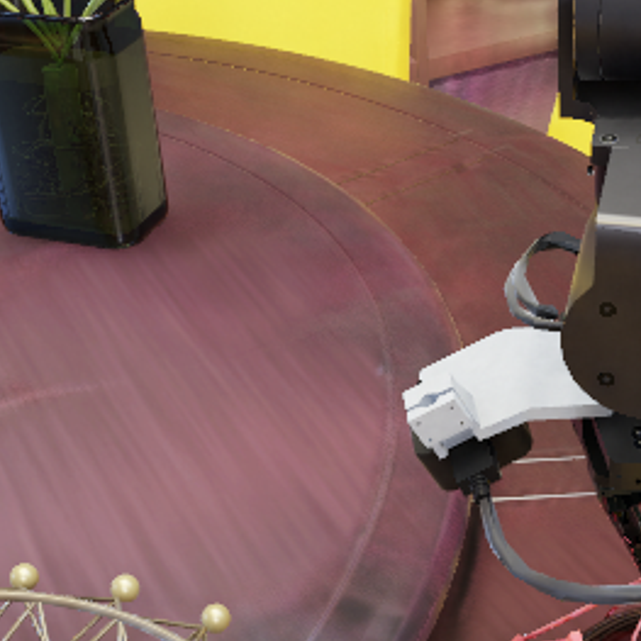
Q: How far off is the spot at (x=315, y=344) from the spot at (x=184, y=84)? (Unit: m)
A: around 0.58m
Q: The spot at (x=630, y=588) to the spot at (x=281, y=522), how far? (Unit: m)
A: around 0.40m
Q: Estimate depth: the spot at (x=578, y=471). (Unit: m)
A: around 0.99m
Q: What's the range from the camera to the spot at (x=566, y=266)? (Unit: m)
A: around 1.22m
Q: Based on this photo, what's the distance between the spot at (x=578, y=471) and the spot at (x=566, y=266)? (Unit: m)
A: around 0.26m
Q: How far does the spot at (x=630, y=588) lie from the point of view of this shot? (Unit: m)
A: around 0.51m
